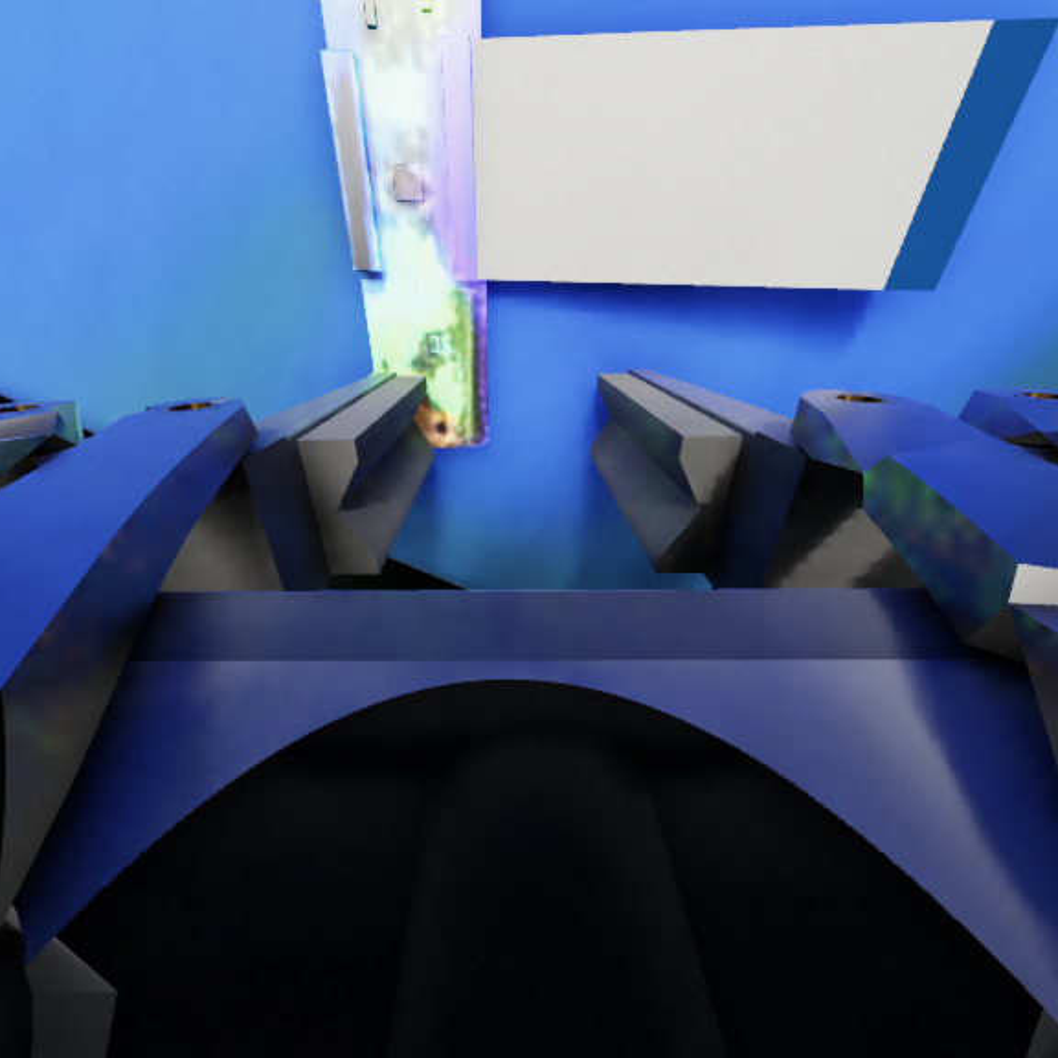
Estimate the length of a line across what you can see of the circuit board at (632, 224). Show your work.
Physical size ≈ 12.1 cm
Edge pixels: (347, 224), (965, 224)
Size in the image = 965 − 347 = 618 px
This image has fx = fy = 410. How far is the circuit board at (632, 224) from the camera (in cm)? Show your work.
Distance from the camera = focal length × physical size ÷ size in the image = 410 × 12.1 ÷ 618 = 8.0 cm
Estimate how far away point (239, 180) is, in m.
0.09
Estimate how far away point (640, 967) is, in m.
0.01
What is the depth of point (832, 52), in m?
0.07
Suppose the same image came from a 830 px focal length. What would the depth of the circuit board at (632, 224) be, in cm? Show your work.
Distance from the camera = focal length × physical size ÷ size in the image = 830 × 12.1 ÷ 618 = 16.3 cm
